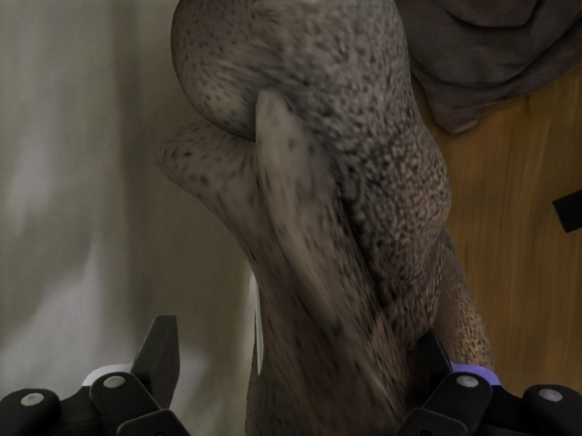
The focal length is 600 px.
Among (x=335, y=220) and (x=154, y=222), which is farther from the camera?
(x=154, y=222)

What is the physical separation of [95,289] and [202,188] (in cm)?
8.6

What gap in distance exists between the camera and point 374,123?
0.500 ft

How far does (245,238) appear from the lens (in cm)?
14.9

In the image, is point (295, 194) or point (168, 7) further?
point (168, 7)

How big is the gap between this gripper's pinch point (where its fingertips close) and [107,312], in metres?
0.076

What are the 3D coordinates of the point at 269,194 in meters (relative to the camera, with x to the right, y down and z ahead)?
(-0.005, -0.006, 0.142)

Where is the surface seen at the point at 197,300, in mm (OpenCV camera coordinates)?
(-54, 48, 343)

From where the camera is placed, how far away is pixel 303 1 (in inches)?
5.61

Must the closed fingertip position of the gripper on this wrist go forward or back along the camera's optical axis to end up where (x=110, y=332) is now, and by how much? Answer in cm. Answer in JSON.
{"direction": "forward", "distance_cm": 3.0}

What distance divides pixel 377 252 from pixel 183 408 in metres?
0.211

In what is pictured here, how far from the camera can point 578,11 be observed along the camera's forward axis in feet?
3.602

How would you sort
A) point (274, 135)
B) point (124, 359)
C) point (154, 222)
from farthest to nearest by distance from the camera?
point (154, 222) > point (124, 359) > point (274, 135)

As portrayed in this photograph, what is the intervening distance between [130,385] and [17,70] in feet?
0.299

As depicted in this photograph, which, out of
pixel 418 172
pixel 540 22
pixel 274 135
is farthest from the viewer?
pixel 540 22

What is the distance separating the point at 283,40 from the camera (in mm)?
144

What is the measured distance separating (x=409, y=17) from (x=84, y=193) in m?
1.092

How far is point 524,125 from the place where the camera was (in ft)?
4.063

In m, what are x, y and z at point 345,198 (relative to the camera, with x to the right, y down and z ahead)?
(0.014, -0.005, 0.152)

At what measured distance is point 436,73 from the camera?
120.0 cm

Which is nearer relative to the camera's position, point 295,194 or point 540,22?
point 295,194

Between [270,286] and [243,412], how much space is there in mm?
370

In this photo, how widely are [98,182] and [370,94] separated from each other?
0.368ft

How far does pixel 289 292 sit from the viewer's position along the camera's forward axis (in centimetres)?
14.0

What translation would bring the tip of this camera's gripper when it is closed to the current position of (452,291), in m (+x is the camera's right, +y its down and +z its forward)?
(0.088, 0.002, 0.124)

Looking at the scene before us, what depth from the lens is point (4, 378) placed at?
16.7 cm

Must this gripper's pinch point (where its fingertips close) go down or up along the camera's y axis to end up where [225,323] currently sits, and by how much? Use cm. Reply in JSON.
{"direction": "down", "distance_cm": 3.4}
